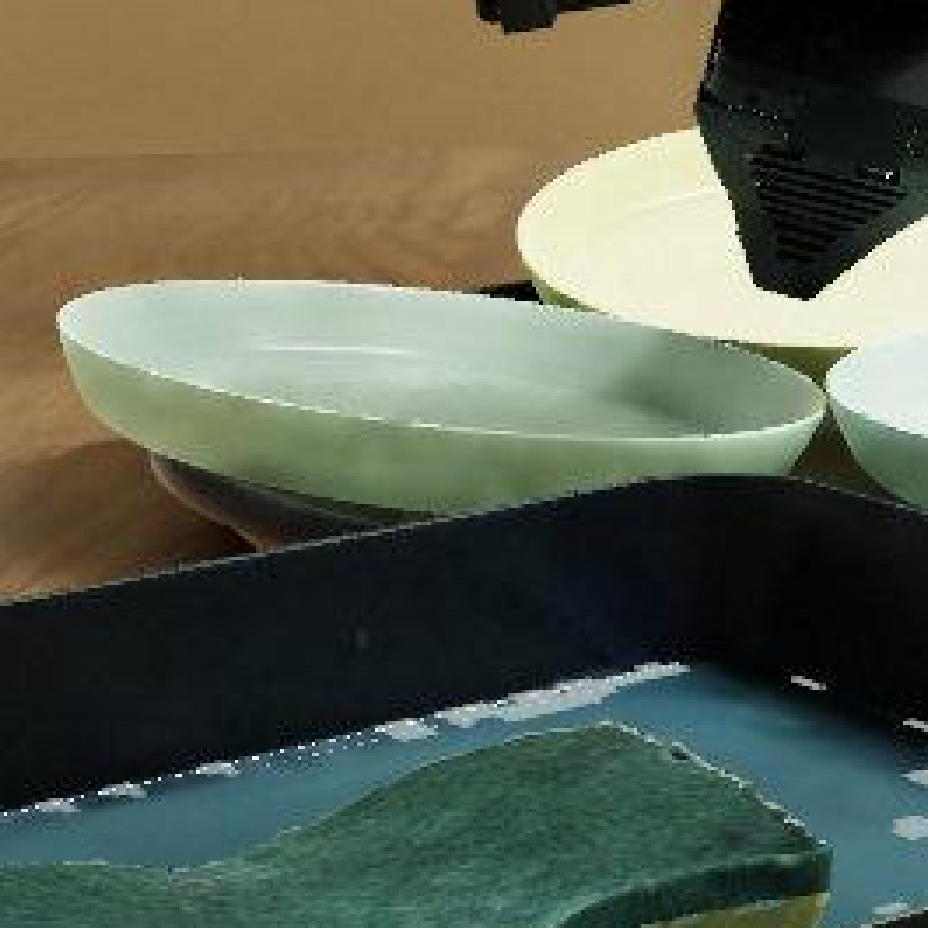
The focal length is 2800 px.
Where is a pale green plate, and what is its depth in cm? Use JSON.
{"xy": [292, 355], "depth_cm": 75.0}
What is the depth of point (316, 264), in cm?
103.8
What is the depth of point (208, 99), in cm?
138.6
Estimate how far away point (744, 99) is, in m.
0.613
